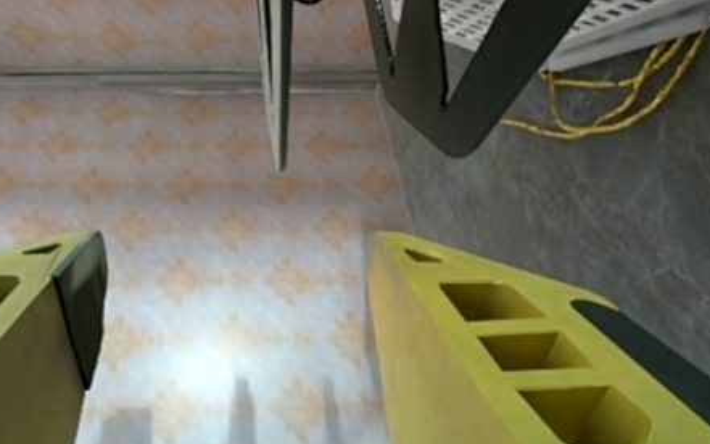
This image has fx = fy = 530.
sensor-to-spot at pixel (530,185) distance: 43.1 centimeters
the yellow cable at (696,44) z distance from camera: 28.5 centimeters
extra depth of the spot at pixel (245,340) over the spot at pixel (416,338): 48.8 centimeters
